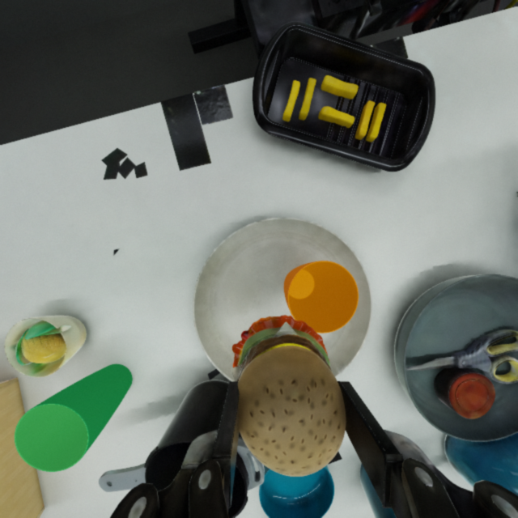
So is the black container at <299, 43> left of the fingers, or right of them? right
Give the depth of the red round container at <468, 391> relative to the camera. 24 centimeters
Which is closest to the gripper fingers — the orange cup at <320, 303> or the small bowl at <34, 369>? the orange cup
